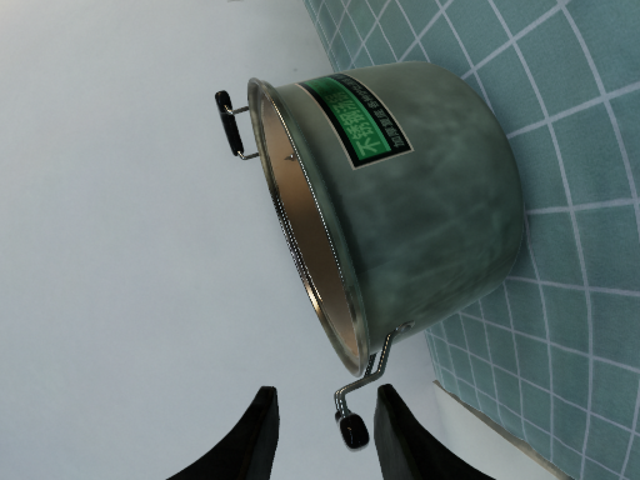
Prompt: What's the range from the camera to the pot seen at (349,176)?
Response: ~140 mm

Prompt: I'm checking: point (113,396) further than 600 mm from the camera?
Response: no

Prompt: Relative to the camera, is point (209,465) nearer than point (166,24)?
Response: yes

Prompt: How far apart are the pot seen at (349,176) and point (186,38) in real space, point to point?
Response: ~372 mm

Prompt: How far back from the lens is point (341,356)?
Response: ~253 mm

